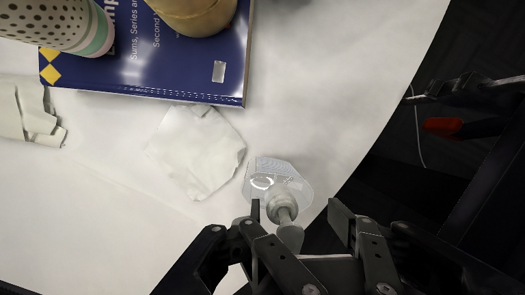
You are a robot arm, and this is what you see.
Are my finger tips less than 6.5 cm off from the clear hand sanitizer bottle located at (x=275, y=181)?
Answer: yep
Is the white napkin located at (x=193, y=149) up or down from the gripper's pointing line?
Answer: up
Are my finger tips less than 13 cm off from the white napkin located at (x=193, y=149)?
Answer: nope
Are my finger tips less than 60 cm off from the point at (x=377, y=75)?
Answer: yep
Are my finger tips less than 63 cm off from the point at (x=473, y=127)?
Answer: yep
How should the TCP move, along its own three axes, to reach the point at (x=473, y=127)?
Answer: right: 26.7 cm, up: 6.8 cm and forward: 9.8 cm
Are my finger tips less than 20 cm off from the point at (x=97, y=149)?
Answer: nope
